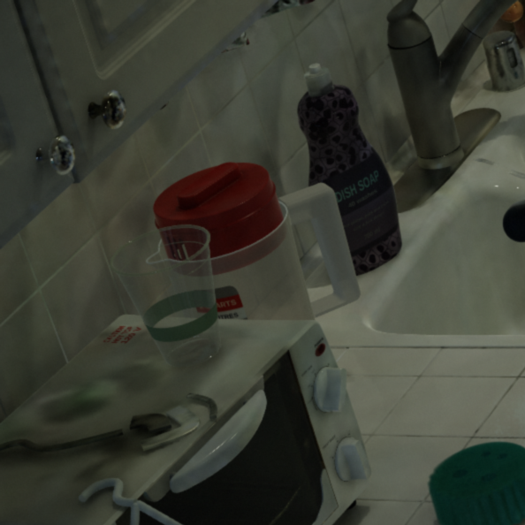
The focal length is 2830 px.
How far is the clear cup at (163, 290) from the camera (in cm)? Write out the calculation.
Actual span ≈ 12.5 cm
Edges: (157, 229), (171, 365)
Span in the image = √((171 − 157)² + (365 − 229)²) = 137 px
Depth = focal length × actual span / span in the image = 2830 × 12.5 / 137 = 258.2 cm
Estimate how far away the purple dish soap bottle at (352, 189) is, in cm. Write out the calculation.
Actual span ≈ 22.5 cm
Edges: (304, 80), (385, 263)
Span in the image = √((385 − 304)² + (263 − 80)²) = 200 px
Depth = focal length × actual span / span in the image = 2830 × 22.5 / 200 = 318.4 cm
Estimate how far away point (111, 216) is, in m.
2.817
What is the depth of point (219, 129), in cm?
299.2
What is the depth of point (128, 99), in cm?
229.8
